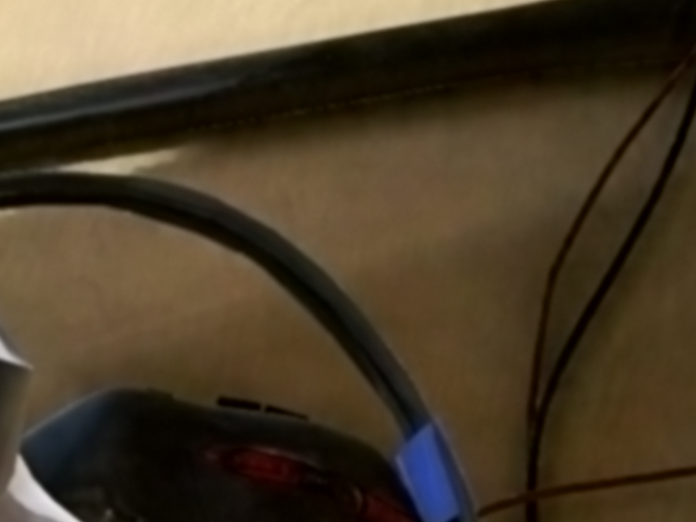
What's the depth to the point at (96, 69) (m)? -> 1.46
What's the depth to the black keyboard cable seen at (689, 111) (m)? -> 1.42
What's the depth to the point at (679, 39) (m)? -> 1.46
What's the depth to the point at (474, 445) (m)? -> 1.34
What's the depth to the point at (513, 287) (m)? -> 1.39
What's the depth to the point at (127, 92) (m)? -> 1.43
Let me know the depth of the point at (273, 429). Give it in m. -> 1.30
From the camera, how far is the point at (663, 491) (m)? -> 1.33
